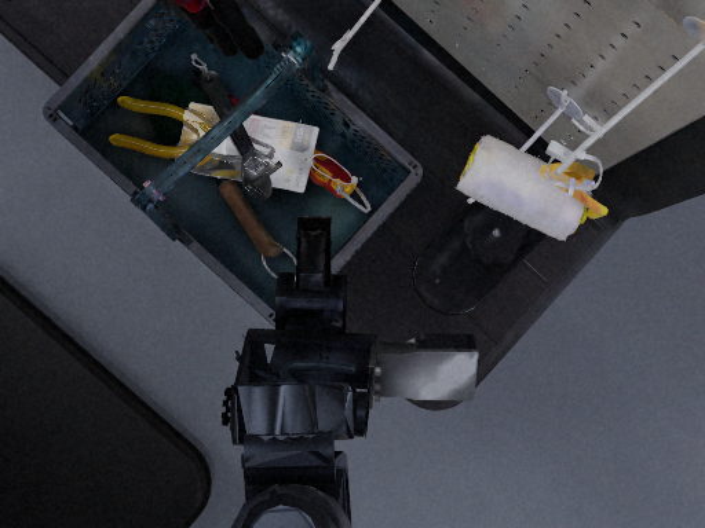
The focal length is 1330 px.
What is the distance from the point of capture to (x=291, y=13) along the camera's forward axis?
1.379 meters

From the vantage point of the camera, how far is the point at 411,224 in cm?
137.1

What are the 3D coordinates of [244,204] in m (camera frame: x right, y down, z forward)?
(-0.109, -0.060, 1.339)

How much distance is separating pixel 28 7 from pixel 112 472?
0.727 meters

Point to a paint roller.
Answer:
(490, 175)

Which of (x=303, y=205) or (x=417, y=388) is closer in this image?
(x=417, y=388)

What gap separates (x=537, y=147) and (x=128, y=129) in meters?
0.420

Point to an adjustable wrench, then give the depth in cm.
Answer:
[249,186], 130.7 cm

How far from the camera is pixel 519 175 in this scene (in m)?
0.851

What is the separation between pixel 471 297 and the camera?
136.4 centimetres

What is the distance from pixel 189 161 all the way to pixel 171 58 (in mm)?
297

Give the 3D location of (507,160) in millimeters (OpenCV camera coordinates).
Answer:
(99, -67, 853)

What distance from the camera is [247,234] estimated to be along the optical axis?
1359 millimetres

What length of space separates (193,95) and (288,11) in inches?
5.29

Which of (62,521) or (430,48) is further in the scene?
(62,521)

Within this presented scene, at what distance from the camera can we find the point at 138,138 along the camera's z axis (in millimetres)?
1361

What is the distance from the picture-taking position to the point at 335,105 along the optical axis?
1238 mm

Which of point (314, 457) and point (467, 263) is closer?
point (314, 457)

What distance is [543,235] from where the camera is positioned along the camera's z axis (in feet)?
4.496

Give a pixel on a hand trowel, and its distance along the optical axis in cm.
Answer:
[259,234], 133.2 cm
